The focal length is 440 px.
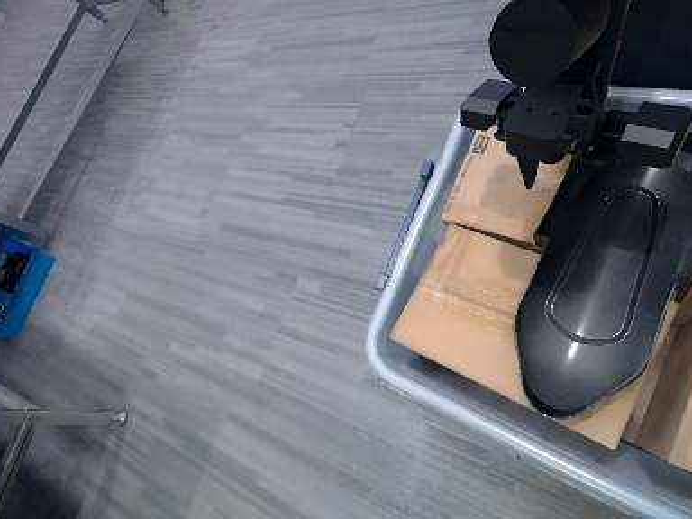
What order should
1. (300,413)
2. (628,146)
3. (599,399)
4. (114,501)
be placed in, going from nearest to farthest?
(628,146), (599,399), (300,413), (114,501)

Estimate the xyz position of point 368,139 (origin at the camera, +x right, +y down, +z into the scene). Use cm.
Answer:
(7.2, -37.9, 137.7)

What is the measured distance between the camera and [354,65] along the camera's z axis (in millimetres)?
1517

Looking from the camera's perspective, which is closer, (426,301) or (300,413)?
(426,301)

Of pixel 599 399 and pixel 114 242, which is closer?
pixel 599 399

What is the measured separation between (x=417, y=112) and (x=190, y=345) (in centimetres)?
103.8

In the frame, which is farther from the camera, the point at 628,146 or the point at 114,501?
the point at 114,501

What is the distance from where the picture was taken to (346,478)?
1.059 meters

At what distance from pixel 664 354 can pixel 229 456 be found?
108.7 cm

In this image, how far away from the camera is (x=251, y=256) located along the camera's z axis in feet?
4.746

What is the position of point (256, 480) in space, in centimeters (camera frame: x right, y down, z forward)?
(-23.8, 59.0, 117.0)

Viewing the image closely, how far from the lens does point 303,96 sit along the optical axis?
1586mm

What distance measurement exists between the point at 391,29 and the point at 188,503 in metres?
1.617

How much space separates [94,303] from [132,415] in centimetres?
54.1

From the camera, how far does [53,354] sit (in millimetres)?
1777

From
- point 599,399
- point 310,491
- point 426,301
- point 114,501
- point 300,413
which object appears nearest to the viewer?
point 599,399

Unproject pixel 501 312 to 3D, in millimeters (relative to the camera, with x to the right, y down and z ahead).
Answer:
(177, 60, 492)

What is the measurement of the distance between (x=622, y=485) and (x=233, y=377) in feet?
3.600

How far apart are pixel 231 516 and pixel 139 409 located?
508 millimetres

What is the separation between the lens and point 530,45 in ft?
0.922

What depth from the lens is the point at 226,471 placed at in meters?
1.224

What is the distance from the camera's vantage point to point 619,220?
469 millimetres

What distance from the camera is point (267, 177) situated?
1.535m
